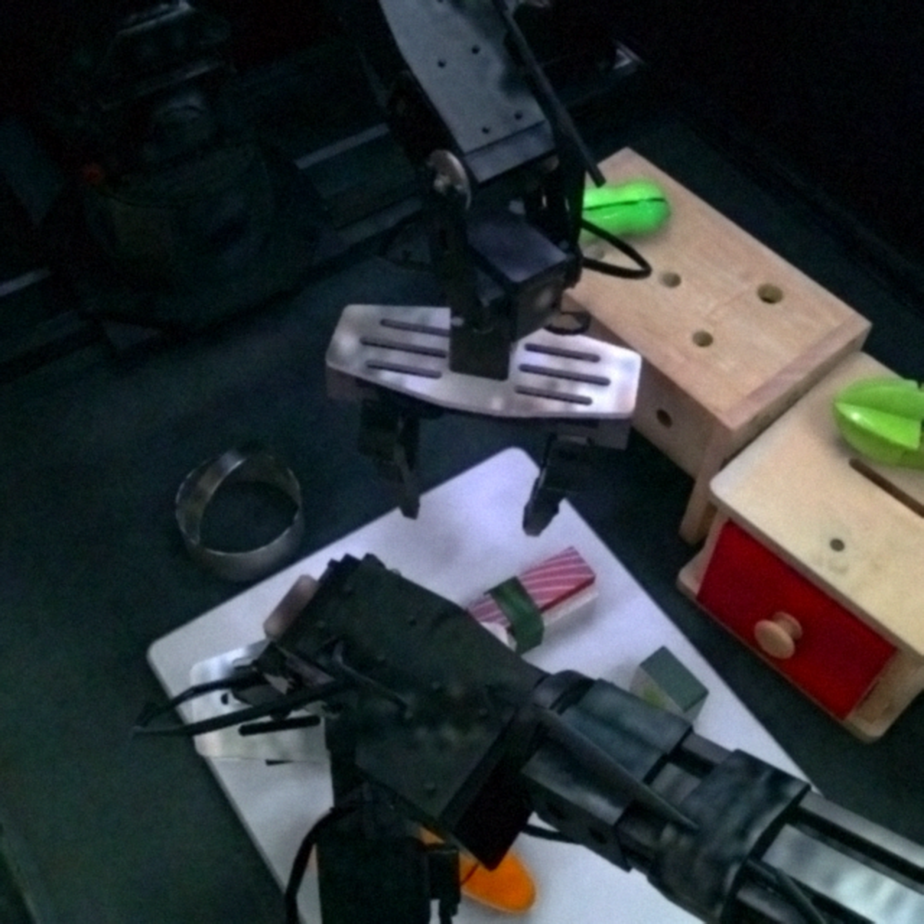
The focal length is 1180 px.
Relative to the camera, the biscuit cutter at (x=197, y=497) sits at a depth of 28 in.
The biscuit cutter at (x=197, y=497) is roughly 3 in across.
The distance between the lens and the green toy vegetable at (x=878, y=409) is 26 in.
